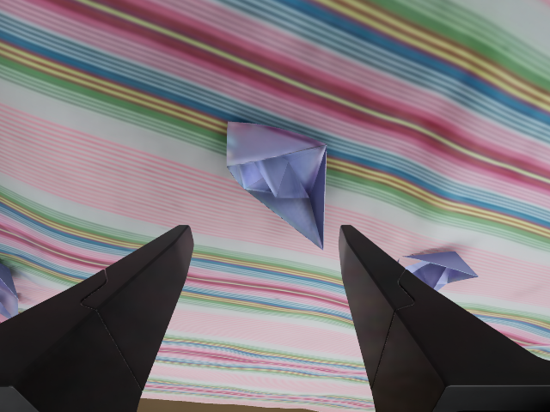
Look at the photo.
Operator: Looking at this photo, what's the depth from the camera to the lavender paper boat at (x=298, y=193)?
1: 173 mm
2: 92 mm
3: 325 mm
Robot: 1
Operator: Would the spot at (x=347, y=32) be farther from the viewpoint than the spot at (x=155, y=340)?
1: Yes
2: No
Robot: 1
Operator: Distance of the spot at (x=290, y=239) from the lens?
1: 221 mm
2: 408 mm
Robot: 1
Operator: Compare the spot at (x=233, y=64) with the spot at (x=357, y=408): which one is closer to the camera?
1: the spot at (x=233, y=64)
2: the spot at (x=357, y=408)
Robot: 1
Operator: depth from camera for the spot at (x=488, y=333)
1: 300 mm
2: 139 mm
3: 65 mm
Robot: 3
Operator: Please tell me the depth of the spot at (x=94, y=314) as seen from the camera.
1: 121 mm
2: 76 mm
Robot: 2
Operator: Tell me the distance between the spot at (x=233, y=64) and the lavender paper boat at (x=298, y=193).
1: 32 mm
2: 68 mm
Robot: 2
